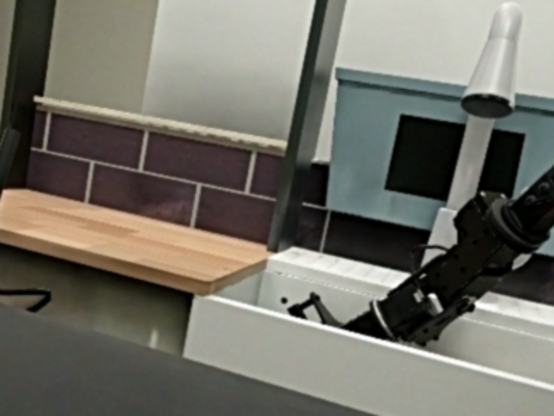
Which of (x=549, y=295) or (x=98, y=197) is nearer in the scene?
(x=549, y=295)

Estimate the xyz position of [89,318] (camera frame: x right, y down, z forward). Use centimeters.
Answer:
(-15.4, 9.0, 52.9)

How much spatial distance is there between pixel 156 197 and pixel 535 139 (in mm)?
396

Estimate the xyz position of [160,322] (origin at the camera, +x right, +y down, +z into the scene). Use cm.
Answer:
(-9.2, 9.0, 51.4)

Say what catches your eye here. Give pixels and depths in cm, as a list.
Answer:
- tap spout [494, 97]: 52.3 cm

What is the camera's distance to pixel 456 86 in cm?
66.1

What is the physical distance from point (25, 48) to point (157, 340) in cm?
41.7

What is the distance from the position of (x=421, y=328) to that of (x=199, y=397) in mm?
261

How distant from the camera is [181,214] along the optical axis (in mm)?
748

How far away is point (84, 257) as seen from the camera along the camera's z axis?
1.661ft

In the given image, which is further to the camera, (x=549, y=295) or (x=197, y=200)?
(x=197, y=200)

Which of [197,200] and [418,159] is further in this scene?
[197,200]

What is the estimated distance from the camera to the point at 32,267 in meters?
0.541

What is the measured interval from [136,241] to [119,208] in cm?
18.7

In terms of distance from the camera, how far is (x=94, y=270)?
0.526 m

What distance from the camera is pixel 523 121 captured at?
651mm

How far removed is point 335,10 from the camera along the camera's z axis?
696 millimetres

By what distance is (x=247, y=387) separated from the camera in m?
0.359
